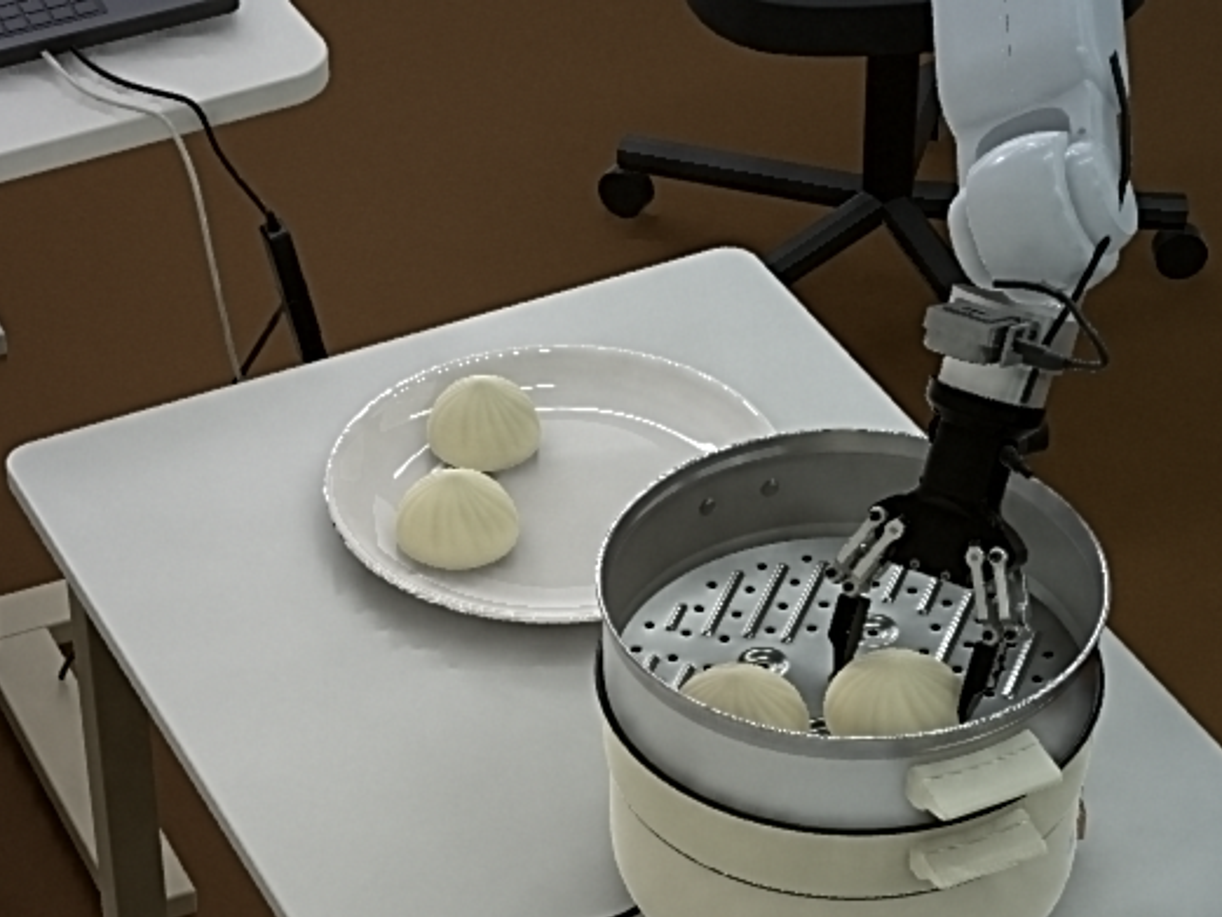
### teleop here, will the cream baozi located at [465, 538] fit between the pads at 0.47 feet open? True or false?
True.

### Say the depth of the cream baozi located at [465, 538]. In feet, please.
9.3

